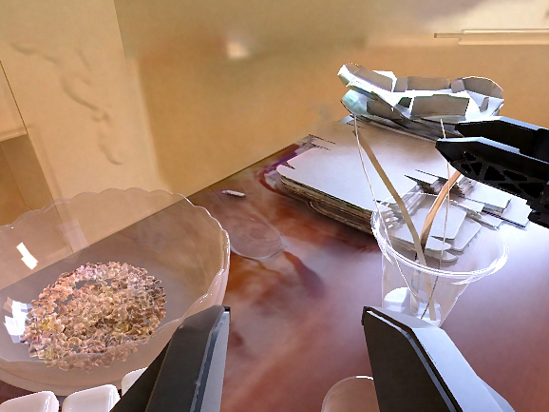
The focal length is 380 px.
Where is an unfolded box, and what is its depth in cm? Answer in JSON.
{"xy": [368, 81], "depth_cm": 70.1}
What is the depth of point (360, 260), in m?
0.40
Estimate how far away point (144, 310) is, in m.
0.32
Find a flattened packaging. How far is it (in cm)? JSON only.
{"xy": [377, 119], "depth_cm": 64.8}
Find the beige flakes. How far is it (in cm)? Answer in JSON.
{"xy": [85, 323], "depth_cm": 30.8}
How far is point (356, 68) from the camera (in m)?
0.70
